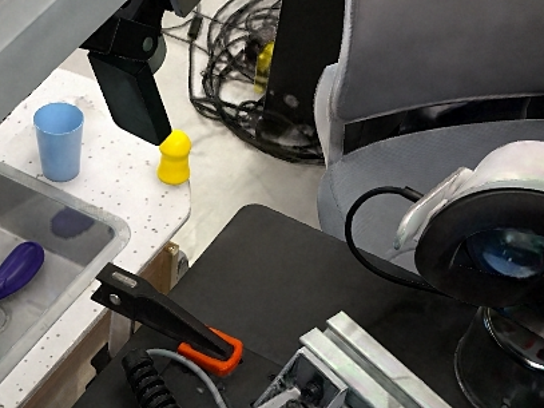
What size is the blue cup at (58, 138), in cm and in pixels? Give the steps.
True size ≈ 7.7 cm
Edge pixels: (58, 101), (58, 181)
Size in pixels = 181 − 101 = 80 px
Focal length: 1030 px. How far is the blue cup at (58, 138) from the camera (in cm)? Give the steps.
Depth = focal length × true size / size in pixels = 1030 × 7.7 / 80 = 99.1 cm
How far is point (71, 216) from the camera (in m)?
1.00
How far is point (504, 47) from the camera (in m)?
1.20
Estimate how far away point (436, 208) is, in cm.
61.0
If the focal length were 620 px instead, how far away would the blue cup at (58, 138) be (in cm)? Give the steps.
Depth = focal length × true size / size in pixels = 620 × 7.7 / 80 = 59.7 cm
